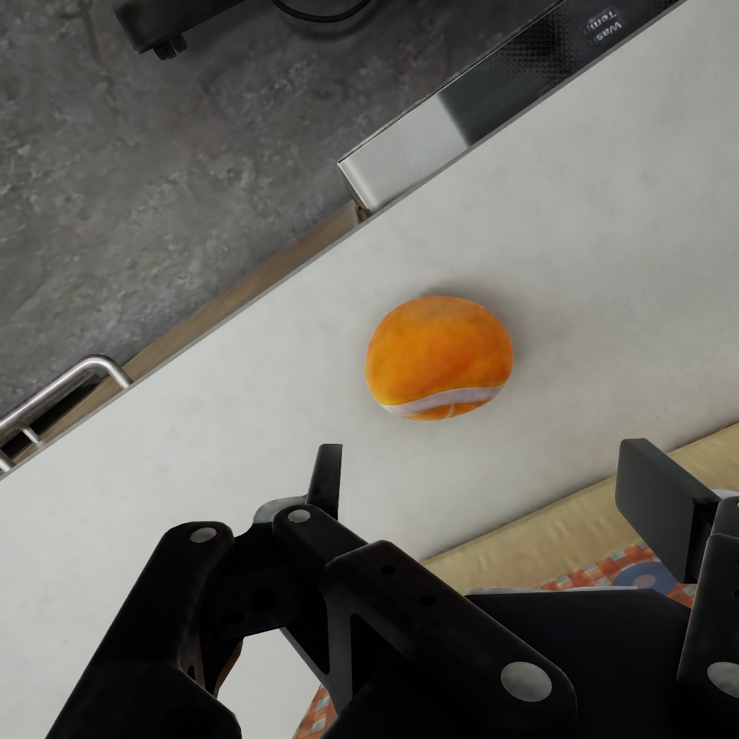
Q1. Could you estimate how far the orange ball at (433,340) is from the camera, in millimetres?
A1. The camera is 183 mm from the orange ball at (433,340).

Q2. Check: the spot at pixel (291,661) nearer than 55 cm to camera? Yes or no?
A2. yes

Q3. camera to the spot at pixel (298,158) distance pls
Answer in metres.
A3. The camera is 1.024 m from the spot at pixel (298,158).

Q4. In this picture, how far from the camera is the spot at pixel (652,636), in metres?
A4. Around 0.083 m.

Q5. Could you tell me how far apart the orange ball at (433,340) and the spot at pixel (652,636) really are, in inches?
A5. That's roughly 4.5 in.

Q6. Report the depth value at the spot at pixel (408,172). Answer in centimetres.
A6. The spot at pixel (408,172) sits about 27.2 cm away.

